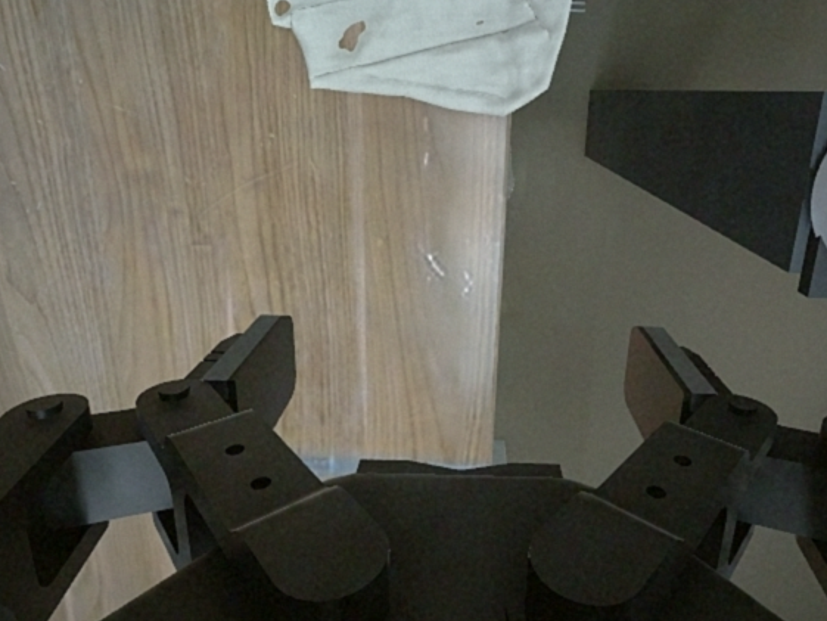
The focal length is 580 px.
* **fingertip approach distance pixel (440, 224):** 299 millimeters
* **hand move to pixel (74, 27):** left by 272 millimeters; up by 107 millimeters; forward by 299 millimeters
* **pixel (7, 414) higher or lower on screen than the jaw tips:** lower
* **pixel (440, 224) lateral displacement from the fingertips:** left by 20 millimeters
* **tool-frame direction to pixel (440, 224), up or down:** down
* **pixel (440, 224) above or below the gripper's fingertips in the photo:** above
